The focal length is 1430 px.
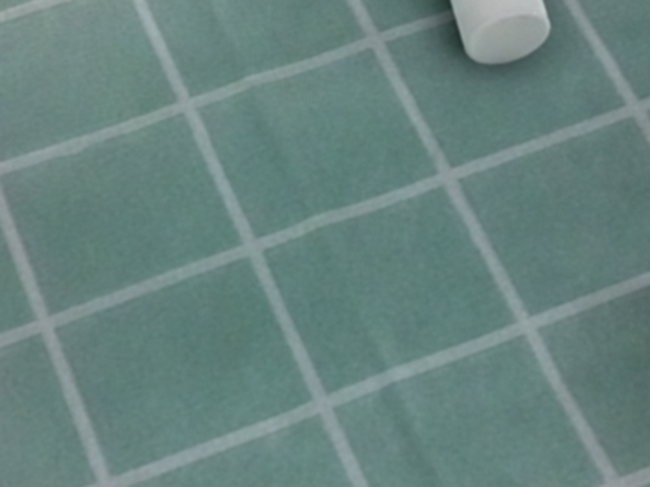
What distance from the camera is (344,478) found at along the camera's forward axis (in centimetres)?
28.9

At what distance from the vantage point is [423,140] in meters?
0.326

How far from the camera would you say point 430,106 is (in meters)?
0.330

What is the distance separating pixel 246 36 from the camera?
13.27 inches

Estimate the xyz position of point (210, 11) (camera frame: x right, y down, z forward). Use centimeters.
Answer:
(-2.7, -5.5, 34.0)

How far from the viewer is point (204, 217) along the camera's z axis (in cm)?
31.6

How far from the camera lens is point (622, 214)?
31.9 cm

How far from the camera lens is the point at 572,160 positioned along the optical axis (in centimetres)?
32.5

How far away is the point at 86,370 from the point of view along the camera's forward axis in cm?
29.9

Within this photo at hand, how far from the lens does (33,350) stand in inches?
11.82
